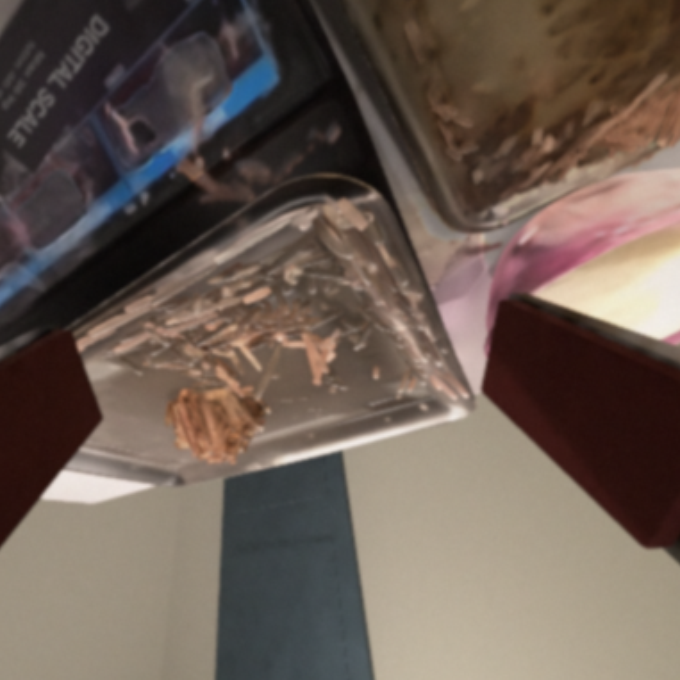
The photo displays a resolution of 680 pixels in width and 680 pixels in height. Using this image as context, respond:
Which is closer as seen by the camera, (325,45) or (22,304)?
(325,45)

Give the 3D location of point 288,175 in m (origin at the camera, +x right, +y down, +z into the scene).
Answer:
(-0.022, -0.062, 0.129)

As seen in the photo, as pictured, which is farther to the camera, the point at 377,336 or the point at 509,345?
the point at 377,336

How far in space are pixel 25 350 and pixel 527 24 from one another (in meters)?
0.240

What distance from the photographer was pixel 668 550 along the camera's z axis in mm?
50

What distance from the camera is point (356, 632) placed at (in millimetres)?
1422

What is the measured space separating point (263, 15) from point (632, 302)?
260mm

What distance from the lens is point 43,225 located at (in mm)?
142

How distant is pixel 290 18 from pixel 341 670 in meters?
1.971

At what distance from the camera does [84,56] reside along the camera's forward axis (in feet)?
0.393

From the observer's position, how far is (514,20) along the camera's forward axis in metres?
0.176

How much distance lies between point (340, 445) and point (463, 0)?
285mm

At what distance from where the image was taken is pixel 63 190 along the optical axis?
135 mm

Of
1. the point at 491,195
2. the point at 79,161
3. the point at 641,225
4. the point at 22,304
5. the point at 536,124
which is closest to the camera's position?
the point at 79,161

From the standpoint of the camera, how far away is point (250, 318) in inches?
6.07

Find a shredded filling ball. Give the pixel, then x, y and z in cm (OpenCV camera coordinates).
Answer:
(222, 427), at (-7.7, 5.6, 20.1)

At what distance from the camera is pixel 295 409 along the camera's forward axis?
0.837 ft

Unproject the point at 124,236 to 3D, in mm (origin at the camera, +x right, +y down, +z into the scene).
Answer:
(-95, -45, 136)
